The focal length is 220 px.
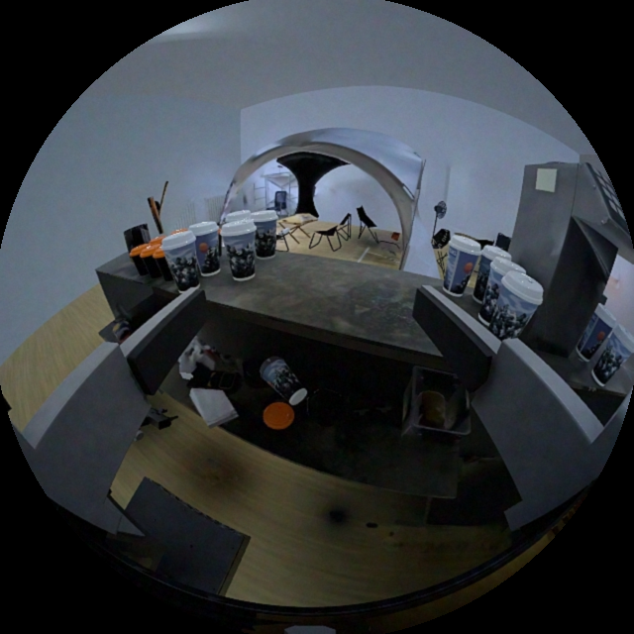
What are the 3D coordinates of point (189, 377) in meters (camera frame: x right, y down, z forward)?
(-0.440, 0.210, 0.666)

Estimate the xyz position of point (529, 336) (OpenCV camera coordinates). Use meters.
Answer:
(0.458, 0.042, 0.326)

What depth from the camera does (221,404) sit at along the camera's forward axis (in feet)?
1.92

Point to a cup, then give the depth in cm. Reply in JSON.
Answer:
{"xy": [237, 253], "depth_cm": 49.8}

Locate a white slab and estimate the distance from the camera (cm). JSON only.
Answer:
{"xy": [217, 415], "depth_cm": 55.4}

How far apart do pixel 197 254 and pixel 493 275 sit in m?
0.72

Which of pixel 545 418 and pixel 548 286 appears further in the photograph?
pixel 548 286

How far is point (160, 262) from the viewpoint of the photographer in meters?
0.52

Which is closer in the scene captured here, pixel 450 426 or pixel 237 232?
pixel 237 232

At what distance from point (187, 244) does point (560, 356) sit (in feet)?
3.06

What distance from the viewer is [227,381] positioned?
0.66 m

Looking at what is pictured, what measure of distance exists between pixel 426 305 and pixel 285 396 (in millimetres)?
590

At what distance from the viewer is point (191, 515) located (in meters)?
0.50

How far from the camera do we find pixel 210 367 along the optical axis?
2.277 ft

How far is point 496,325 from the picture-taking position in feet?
1.05

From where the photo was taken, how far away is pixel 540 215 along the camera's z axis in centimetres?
28.0

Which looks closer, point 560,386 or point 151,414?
point 560,386

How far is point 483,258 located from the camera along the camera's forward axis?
0.43m

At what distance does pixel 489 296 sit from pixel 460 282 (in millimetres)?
110
